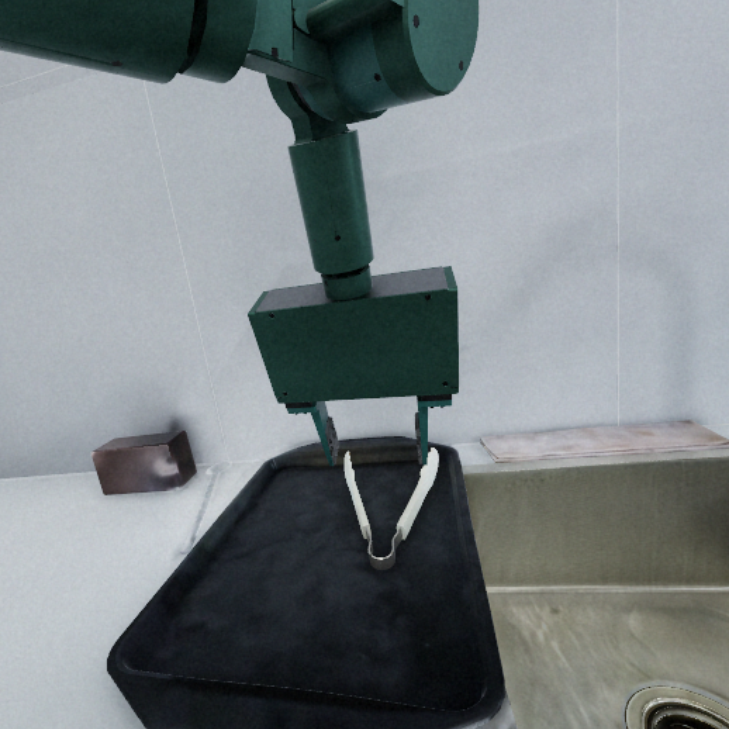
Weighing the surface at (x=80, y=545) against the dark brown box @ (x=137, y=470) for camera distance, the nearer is the surface at (x=80, y=545).
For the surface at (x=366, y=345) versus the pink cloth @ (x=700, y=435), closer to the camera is the surface at (x=366, y=345).
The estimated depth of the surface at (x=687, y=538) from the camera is 21 inches.
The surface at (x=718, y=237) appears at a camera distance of 22 inches.
